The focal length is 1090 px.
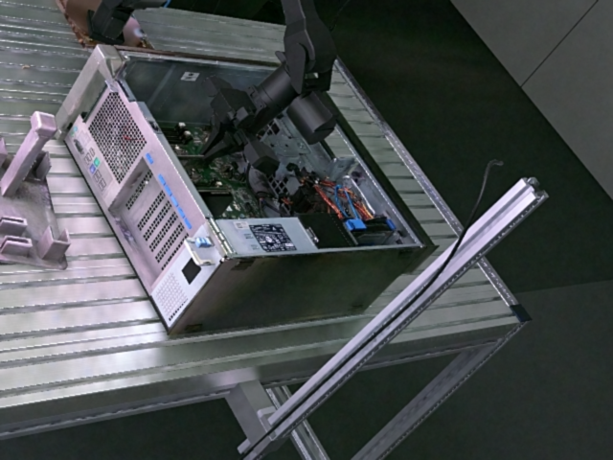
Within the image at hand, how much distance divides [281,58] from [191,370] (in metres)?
0.52

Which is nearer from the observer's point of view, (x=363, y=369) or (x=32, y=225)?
(x=32, y=225)

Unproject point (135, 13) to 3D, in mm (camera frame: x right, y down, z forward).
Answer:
(-326, -412, 2076)

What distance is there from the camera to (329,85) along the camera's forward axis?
1.71 m

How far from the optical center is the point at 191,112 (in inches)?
72.87

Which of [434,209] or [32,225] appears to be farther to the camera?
[434,209]

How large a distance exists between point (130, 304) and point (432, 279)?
1.465 ft

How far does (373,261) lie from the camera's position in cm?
167.6

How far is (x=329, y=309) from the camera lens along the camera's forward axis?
1.74 metres

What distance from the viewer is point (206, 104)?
6.090ft

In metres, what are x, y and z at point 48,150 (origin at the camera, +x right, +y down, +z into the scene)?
(-0.393, -0.120, 1.655)

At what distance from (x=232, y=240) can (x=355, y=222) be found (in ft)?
0.90

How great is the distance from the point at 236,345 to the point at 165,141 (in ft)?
1.03

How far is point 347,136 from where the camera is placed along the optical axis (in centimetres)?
185.1

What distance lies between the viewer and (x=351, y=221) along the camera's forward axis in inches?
65.87

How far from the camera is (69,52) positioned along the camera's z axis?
186.6 cm

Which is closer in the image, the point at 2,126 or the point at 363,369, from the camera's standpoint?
the point at 2,126
